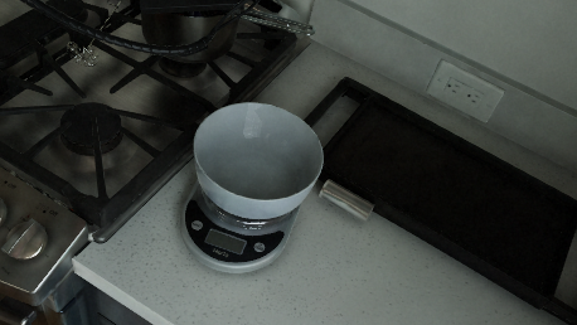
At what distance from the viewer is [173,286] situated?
29.76 inches

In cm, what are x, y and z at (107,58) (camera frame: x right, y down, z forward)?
(-32.6, -18.7, 106.1)

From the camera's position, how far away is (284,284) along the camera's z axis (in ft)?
2.580

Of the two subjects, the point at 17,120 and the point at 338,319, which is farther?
the point at 17,120

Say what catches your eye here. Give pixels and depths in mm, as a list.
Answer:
- small steel cylinder (363, 213): 858 mm
- range knob (23, 234): 714 mm
- black tray (468, 216): 897 mm
- grey bowl (237, 174): 838 mm

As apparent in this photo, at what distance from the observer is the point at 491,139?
3.462ft

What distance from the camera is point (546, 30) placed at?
3.058 ft

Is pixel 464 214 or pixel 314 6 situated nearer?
pixel 464 214

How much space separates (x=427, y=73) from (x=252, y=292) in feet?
1.774

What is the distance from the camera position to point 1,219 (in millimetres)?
747

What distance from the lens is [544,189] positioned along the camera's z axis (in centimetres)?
95.6

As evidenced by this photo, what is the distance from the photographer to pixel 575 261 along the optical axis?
90.1cm

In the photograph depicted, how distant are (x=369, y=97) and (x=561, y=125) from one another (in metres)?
0.329

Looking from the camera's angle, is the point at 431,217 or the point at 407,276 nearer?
the point at 407,276

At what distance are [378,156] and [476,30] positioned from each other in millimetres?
280

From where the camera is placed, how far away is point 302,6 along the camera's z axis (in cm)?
114.7

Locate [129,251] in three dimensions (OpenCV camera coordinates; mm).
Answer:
(-212, 118, 778)

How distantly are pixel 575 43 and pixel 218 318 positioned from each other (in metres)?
0.690
